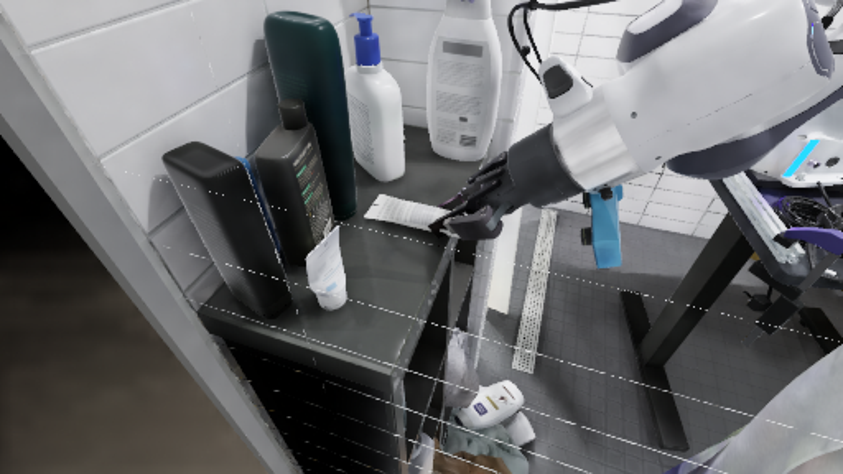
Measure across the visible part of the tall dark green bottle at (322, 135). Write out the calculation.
Physical size ≈ 22.7 cm
Edges: (295, 11), (342, 220)
Apparent size = √((342 - 295)² + (220 - 11)²) = 214 px
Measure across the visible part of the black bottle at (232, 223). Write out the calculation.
Physical size ≈ 17.4 cm
Edges: (191, 141), (278, 315)
Apparent size = √((278 - 191)² + (315 - 141)²) = 195 px
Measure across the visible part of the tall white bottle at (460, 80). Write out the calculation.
Physical size ≈ 10.2 cm
Edges: (426, 80), (500, 80)
Apparent size = 500 - 426 = 74 px
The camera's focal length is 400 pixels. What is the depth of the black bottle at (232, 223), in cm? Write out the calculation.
Depth = focal length × physical size / apparent size = 400 × 17.4 / 195 = 35.7 cm
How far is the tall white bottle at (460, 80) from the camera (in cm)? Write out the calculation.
Depth = focal length × physical size / apparent size = 400 × 10.2 / 74 = 55.1 cm
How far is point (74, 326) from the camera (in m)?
1.568
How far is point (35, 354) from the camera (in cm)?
147.7
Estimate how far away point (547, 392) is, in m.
1.301
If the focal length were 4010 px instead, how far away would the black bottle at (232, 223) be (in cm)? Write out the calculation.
Depth = focal length × physical size / apparent size = 4010 × 17.4 / 195 = 357.8 cm
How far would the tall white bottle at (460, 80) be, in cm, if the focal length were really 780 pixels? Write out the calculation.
Depth = focal length × physical size / apparent size = 780 × 10.2 / 74 = 107.5 cm
